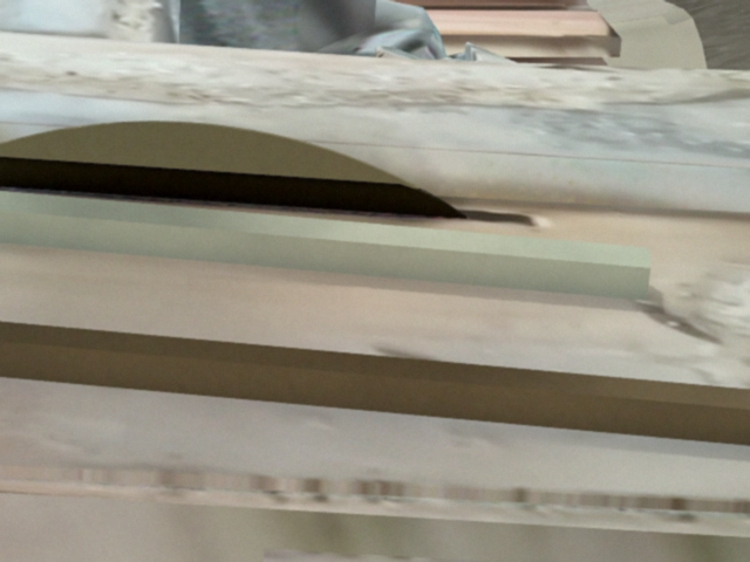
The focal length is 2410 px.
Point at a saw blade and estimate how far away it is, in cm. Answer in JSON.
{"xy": [202, 171], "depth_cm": 68.6}
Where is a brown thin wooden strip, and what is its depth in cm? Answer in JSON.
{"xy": [379, 375], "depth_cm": 56.8}
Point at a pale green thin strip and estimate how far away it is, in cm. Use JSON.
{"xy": [416, 255], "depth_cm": 64.2}
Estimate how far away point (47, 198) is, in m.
0.657
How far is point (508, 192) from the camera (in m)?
0.707
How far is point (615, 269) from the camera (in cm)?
63.9
